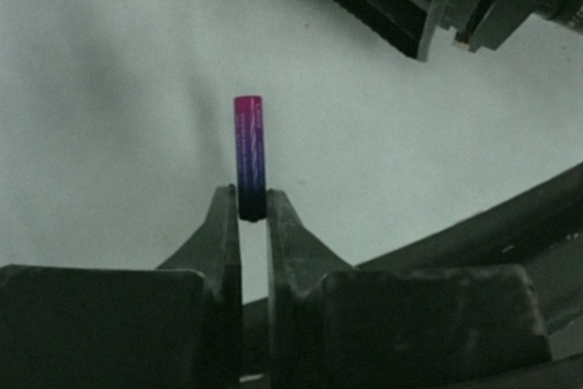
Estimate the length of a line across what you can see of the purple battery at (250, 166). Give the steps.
Physical size ≈ 4.3 cm
Opposite edges: (247, 95), (253, 222)
Size in the image = √((253 − 247)² + (222 − 95)²) = 127 px
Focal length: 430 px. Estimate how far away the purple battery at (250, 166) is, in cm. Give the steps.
Distance from the camera = focal length × physical size / size in the image = 430 × 4.3 / 127 = 14.6 cm
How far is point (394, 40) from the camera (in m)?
0.16
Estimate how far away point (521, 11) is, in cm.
9.6
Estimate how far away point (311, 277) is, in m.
0.07
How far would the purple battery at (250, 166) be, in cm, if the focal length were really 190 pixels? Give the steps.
Distance from the camera = focal length × physical size / size in the image = 190 × 4.3 / 127 = 6.4 cm
